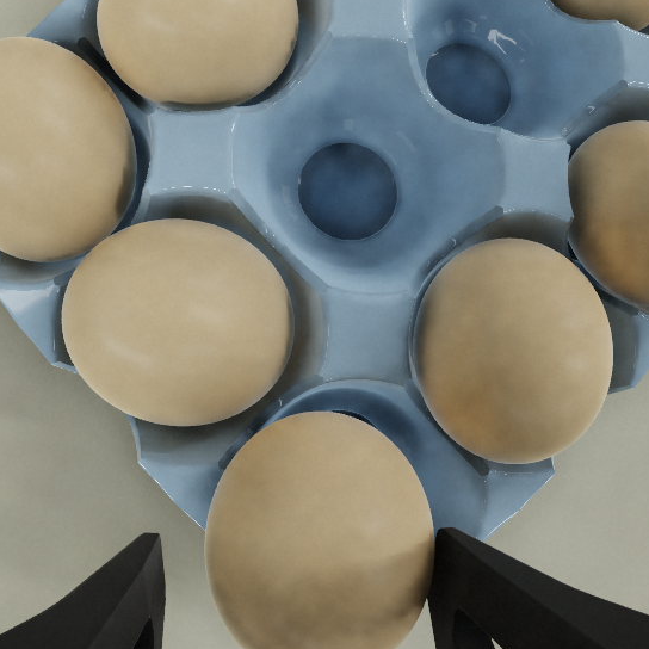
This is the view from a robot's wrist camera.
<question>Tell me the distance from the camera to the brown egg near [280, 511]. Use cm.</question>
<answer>About 8.4 cm</answer>
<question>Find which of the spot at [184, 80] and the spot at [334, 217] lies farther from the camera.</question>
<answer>The spot at [334, 217]</answer>
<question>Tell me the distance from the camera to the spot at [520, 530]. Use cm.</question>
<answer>About 15.0 cm</answer>
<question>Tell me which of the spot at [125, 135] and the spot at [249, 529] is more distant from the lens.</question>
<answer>The spot at [125, 135]</answer>
